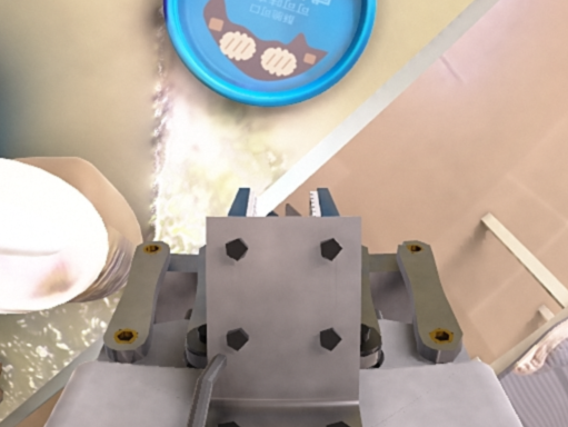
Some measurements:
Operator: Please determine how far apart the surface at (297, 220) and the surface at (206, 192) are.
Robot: ~22.5cm
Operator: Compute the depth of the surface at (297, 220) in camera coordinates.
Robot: ~8.8cm
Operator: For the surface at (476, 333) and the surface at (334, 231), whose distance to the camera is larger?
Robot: the surface at (476, 333)
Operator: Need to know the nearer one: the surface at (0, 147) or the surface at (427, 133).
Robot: the surface at (0, 147)
